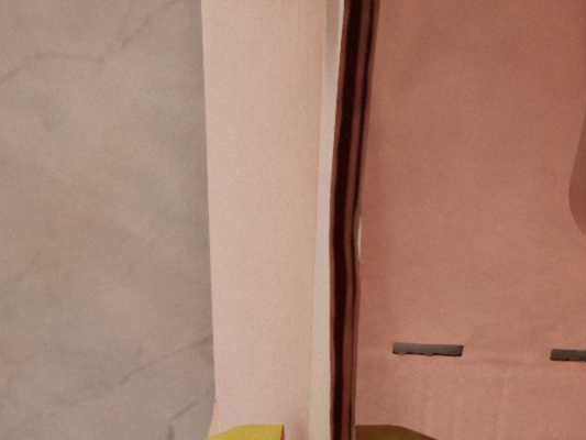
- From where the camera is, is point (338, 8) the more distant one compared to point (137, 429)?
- Nope.
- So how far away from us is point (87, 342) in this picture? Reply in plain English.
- Approximately 24.3 centimeters.
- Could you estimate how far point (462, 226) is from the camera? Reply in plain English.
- Maybe 21.5 centimeters.
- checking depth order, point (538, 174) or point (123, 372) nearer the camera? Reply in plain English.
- Should be point (538, 174).
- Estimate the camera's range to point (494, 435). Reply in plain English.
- Looks like 24.8 centimeters.
